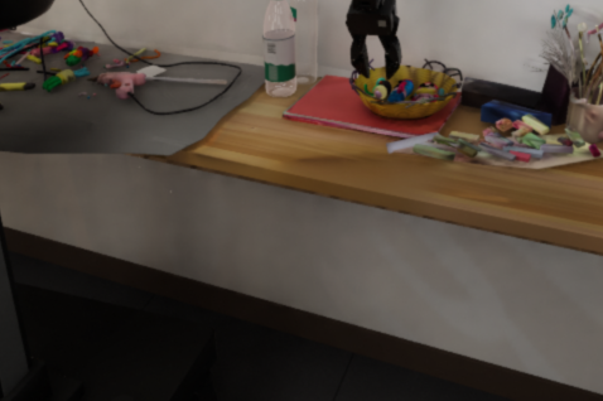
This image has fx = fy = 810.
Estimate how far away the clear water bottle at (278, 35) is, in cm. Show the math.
Real size ≈ 20.2 cm
Endpoints: (277, 0), (280, 96)
Size in the image = √((280 − 277)² + (96 − 0)²) = 96 px
Distance from the camera = focal length × real size ÷ size in the image = 810 × 20.2 ÷ 96 = 170.4 cm
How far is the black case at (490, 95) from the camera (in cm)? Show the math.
Real size ≈ 14.6 cm
Endpoints: (461, 90), (539, 105)
Size in the image = √((539 − 461)² + (105 − 90)²) = 79 px
Distance from the camera = focal length × real size ÷ size in the image = 810 × 14.6 ÷ 79 = 149.7 cm
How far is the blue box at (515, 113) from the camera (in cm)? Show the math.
Real size ≈ 12.4 cm
Endpoints: (480, 110), (551, 117)
Size in the image = √((551 − 480)² + (117 − 110)²) = 71 px
Distance from the camera = focal length × real size ÷ size in the image = 810 × 12.4 ÷ 71 = 141.5 cm
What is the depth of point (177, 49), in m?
1.940
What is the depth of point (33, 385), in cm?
145.9
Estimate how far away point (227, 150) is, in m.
1.463
